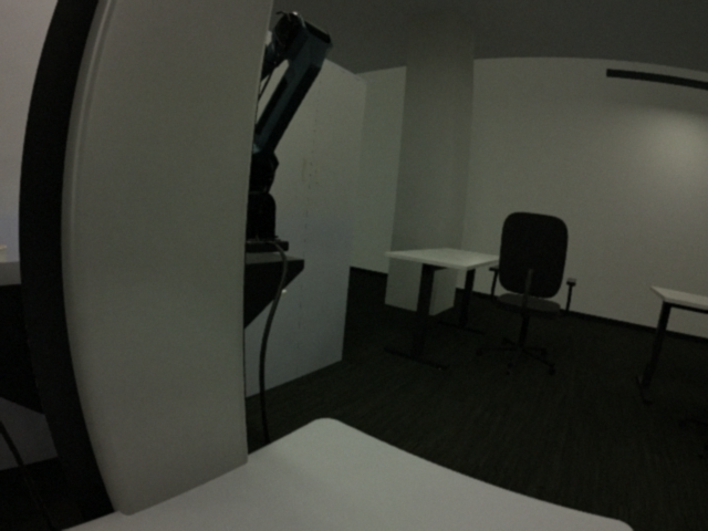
Taking point (32, 439) as the reference, point (310, 322) is farther away by 120.3 cm.
The z-distance from the camera to point (320, 393) is 188.2 cm.
Seen from the camera, point (422, 470) lies at a depth of 34.4 cm.
Point (79, 394) and point (339, 290) sit about 199.9 cm from each other.
